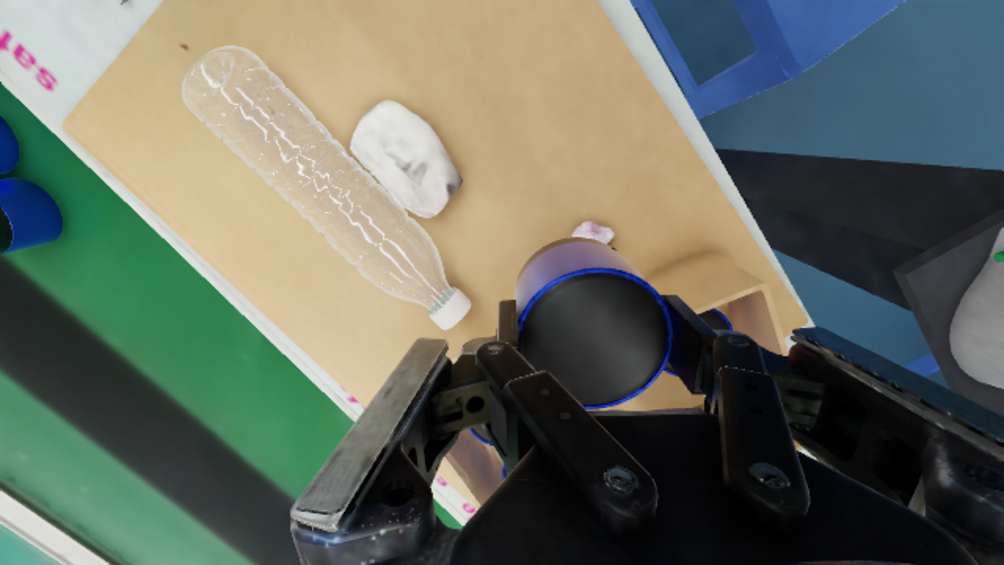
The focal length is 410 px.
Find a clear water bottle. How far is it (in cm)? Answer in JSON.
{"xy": [383, 244], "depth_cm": 28.2}
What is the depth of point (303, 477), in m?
0.46
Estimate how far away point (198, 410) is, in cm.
43.0
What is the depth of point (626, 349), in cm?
15.1
